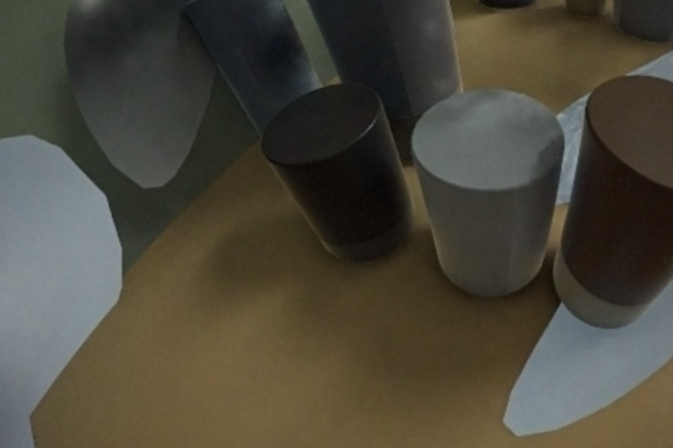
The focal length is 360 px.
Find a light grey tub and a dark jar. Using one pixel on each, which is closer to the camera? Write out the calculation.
Light grey tub: at (483, 171), depth ~ 11.5 cm
Dark jar: at (356, 146), depth ~ 14.9 cm
Compare the depths: 11.5 < 14.9
Closer: light grey tub
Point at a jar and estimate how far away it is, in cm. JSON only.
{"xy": [666, 167], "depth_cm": 7.2}
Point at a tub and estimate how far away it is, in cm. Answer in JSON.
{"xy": [643, 11], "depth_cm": 23.7}
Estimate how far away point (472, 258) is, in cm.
14.6
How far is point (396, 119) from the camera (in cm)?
22.1
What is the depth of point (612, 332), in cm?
13.5
